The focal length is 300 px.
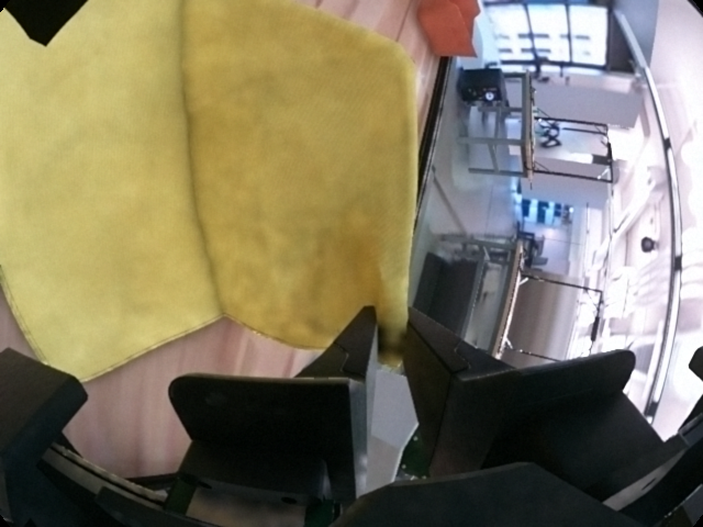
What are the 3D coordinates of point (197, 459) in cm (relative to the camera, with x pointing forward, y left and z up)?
(3.6, 2.4, -3.1)

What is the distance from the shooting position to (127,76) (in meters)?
0.114

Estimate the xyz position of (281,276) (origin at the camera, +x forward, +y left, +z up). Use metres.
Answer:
(0.147, 0.035, -0.006)

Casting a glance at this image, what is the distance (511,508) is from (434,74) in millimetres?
589

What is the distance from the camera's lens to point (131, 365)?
0.158m

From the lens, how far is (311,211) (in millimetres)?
123

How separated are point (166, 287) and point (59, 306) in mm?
75

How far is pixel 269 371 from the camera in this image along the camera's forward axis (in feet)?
0.884

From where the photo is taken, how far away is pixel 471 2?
41.3cm

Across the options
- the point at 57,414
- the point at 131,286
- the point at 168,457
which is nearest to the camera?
the point at 57,414

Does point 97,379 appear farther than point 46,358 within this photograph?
Yes

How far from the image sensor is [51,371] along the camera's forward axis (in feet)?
0.097

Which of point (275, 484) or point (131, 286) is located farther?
point (131, 286)

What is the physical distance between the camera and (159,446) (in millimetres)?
176

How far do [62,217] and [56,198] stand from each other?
1.2cm

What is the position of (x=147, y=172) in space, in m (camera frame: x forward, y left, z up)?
(0.145, 0.123, 0.055)

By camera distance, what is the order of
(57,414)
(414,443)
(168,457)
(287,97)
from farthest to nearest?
(414,443) → (168,457) → (287,97) → (57,414)

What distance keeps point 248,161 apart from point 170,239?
8.1 centimetres

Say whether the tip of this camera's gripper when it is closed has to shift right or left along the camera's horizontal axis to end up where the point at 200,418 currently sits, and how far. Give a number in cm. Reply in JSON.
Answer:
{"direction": "left", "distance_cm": 3.8}

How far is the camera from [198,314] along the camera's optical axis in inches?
7.34

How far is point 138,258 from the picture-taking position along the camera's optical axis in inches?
5.97

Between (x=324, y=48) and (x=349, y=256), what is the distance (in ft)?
0.296

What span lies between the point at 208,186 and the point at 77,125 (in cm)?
9.2

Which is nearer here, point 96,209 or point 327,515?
point 327,515

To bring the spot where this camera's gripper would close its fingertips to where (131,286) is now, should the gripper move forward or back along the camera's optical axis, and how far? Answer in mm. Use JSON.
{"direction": "forward", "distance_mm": 40}

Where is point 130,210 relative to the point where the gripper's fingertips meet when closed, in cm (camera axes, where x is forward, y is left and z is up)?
(3.4, 14.7, 5.3)

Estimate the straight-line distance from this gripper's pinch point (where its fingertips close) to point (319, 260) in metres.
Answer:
0.043
